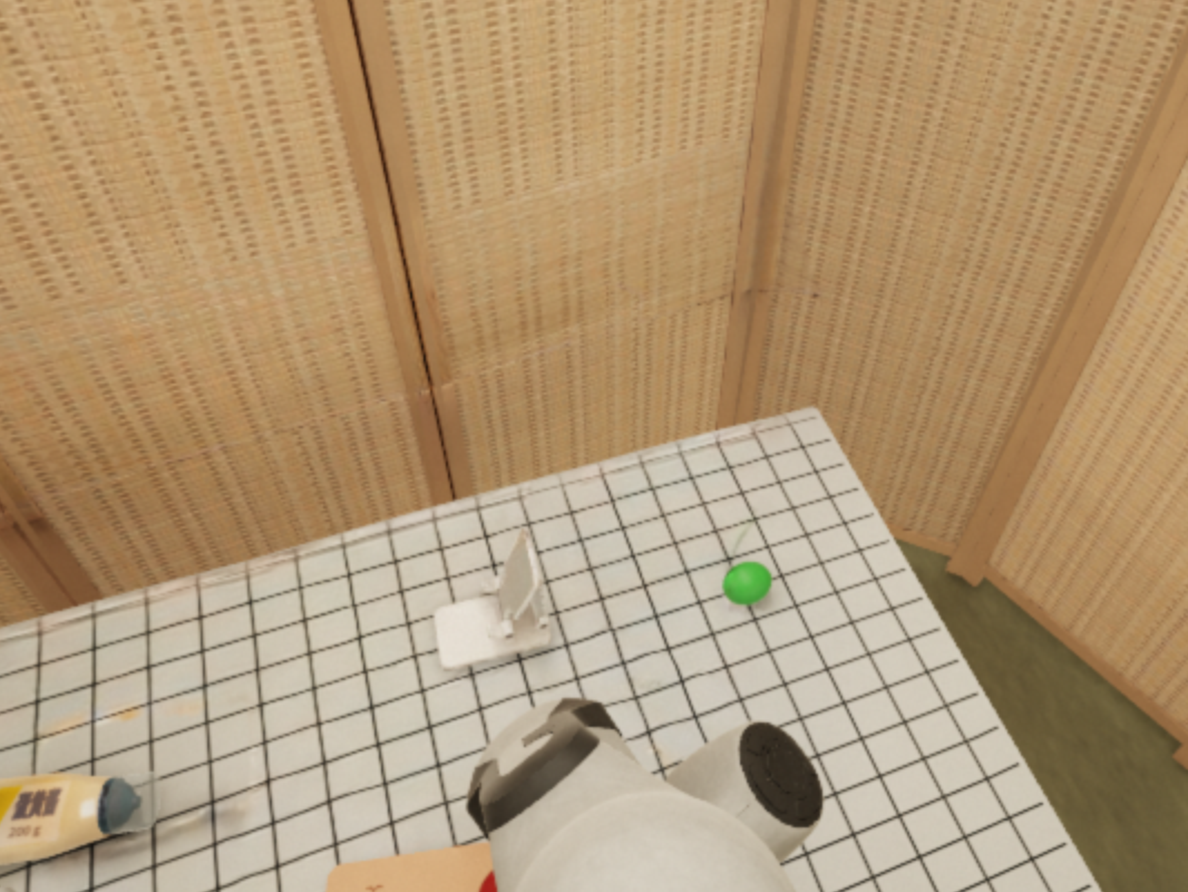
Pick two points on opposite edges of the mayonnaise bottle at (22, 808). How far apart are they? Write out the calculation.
True size ≈ 7.1 cm
Edges: (18, 776), (29, 860)
Size in pixels = √((29 − 18)² + (860 − 776)²) = 85 px
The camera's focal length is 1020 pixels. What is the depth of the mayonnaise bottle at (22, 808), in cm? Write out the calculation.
Depth = focal length × true size / size in pixels = 1020 × 7.1 / 85 = 85.2 cm
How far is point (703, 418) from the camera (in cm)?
183.4
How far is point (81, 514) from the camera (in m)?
1.261
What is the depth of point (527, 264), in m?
1.354
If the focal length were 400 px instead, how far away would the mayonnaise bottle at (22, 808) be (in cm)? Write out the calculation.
Depth = focal length × true size / size in pixels = 400 × 7.1 / 85 = 33.4 cm
